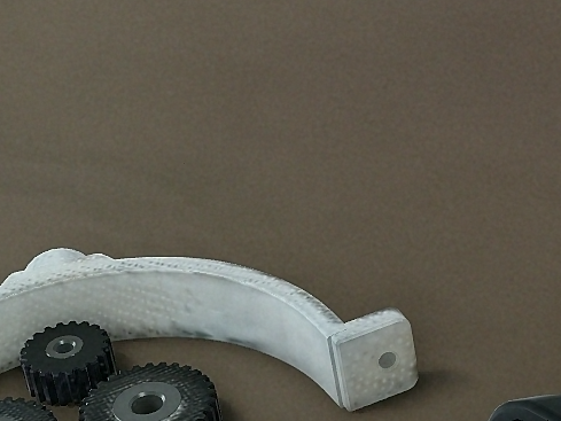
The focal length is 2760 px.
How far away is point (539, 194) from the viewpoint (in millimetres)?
703

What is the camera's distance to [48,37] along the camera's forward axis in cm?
81.5

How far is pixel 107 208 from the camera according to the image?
73.1 cm

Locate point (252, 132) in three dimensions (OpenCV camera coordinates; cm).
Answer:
(-0.7, -2.1, 75.1)

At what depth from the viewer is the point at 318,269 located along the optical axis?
2.268 feet

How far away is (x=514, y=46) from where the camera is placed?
767 mm

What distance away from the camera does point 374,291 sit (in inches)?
26.74

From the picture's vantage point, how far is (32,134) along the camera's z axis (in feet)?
2.524

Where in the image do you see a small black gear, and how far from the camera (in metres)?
(68,358), 0.659 metres

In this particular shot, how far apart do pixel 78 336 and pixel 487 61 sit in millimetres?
160

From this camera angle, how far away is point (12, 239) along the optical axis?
726 mm

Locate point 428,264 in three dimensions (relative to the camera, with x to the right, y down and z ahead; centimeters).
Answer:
(3.7, 1.3, 68.5)

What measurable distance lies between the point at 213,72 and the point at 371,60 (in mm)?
45
